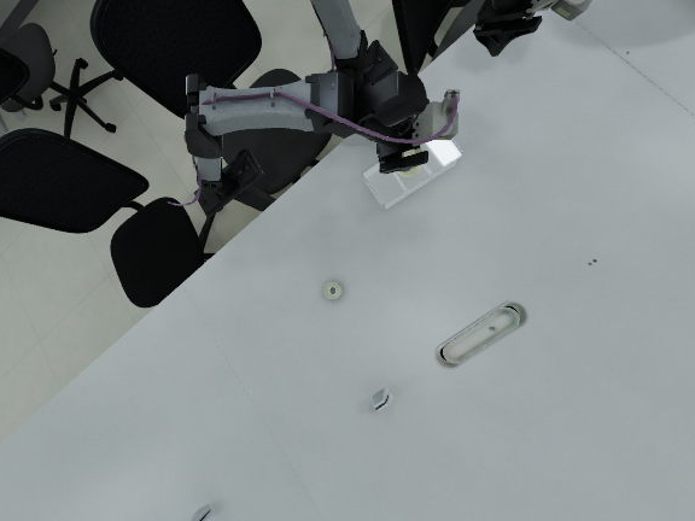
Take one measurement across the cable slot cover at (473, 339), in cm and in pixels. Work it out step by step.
True size ≈ 19.4 cm
Opposite edges: (445, 358), (516, 312)
Size in the image = √((516 - 445)² + (358 - 312)²) = 85 px
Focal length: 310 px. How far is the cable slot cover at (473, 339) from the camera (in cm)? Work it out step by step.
Depth = focal length × true size / size in the image = 310 × 19.4 / 85 = 70.8 cm
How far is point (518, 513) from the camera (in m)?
0.69
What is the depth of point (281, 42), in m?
1.80
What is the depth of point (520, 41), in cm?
74.5
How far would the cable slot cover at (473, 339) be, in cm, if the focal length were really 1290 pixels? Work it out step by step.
Depth = focal length × true size / size in the image = 1290 × 19.4 / 85 = 294.4 cm
